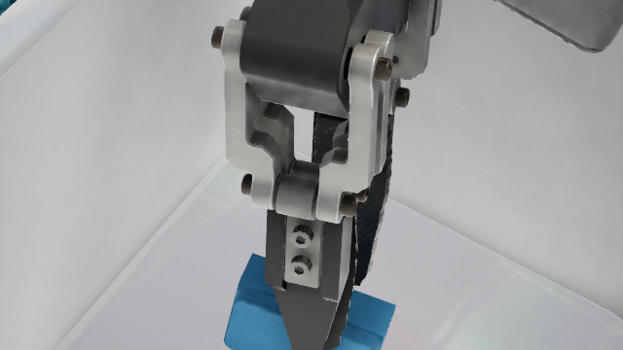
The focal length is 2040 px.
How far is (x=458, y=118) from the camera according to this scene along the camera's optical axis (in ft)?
1.98

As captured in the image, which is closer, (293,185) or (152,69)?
(293,185)

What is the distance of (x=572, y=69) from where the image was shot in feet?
1.89

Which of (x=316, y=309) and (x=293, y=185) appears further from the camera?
(x=316, y=309)

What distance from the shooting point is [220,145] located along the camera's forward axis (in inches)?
24.52

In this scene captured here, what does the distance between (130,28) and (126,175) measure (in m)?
0.06

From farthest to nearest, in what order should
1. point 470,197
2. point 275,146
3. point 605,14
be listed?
1. point 470,197
2. point 275,146
3. point 605,14

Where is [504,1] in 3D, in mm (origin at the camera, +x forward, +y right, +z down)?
(468, 44, -40)

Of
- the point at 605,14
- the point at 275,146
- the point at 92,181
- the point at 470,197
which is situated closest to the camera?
the point at 605,14

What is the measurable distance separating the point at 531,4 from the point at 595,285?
16.8cm

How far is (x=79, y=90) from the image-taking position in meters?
0.49

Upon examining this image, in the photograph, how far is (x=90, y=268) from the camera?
55.8cm

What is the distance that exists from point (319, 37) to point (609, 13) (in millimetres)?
66

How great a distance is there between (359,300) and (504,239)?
0.07 m

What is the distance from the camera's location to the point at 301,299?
0.54m

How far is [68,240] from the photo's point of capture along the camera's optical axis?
0.53 meters

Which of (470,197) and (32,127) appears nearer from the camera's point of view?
(32,127)

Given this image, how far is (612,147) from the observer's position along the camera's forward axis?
58.4 cm

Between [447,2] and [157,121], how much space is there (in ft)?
0.30

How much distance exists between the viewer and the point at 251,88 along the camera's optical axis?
1.597 ft

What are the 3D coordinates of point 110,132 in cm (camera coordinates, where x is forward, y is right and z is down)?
(52.6, -5.2, -1.1)

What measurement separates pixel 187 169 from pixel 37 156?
119 mm

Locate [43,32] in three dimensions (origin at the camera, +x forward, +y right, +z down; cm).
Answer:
(45.8, -6.0, -3.2)
